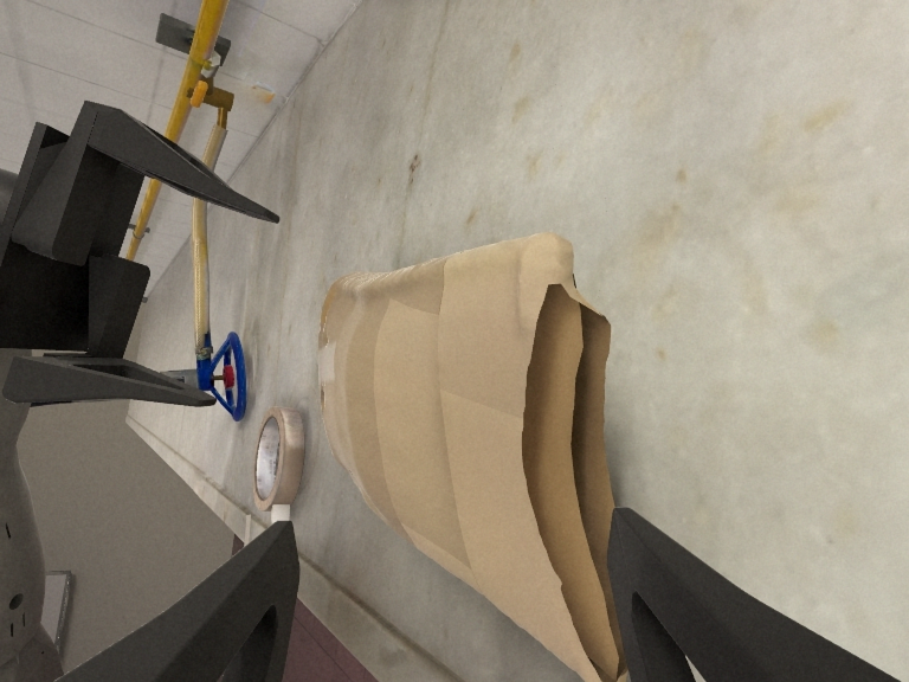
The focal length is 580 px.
Input: The brown paper packaging near (x=388, y=400) closer than 5 cm to the fingertips?
Output: No
Input: Give the lateral move that would center the gripper on the beige tape roll near (x=281, y=424). Reply in plain English.
Output: The side-to-side move that centers the gripper on the beige tape roll near (x=281, y=424) is 15.2 cm left.
Input: What left-right and up-down translation of the end effector aligns it with the folded brown paper near (x=510, y=366), leaving depth alone? Reply in plain English.
Output: The end effector points straight at the folded brown paper near (x=510, y=366) after shifting 1.5 cm right and 1.3 cm up.
Input: How much approach distance remains between the fingertips and the beige tape roll near (x=281, y=424)? Reply in plain English.
Output: Projected onto the approach axis, the distance from the fingertips to the beige tape roll near (x=281, y=424) comes to 35.9 cm.
Input: How far do you have to raise or lower the gripper, in its own frame, to point straight at pixel (x=670, y=315)? Reply in plain English.
Output: In gripper coordinates, the vertical delta from the gripper's pointing axis to pixel (x=670, y=315) is 0.2 cm up.
